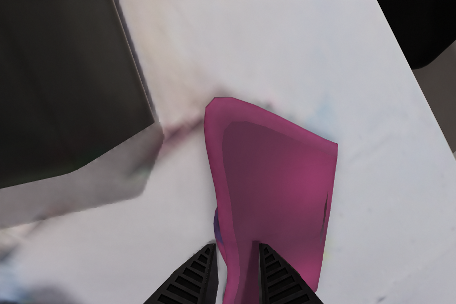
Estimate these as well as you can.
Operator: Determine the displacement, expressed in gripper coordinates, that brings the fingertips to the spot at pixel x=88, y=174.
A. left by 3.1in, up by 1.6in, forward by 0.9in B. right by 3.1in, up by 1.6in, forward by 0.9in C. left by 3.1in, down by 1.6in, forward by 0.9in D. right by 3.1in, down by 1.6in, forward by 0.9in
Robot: A
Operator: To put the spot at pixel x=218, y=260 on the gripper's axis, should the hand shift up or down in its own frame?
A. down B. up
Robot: A
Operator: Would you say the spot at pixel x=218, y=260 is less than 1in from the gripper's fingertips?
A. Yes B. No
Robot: B
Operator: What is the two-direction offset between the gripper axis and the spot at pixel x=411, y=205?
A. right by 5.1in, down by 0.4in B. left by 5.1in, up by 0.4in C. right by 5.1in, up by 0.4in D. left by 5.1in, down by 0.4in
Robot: A
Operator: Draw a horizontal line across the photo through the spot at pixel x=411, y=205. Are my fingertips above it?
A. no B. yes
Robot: A
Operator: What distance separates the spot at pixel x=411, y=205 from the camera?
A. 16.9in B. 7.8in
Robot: B
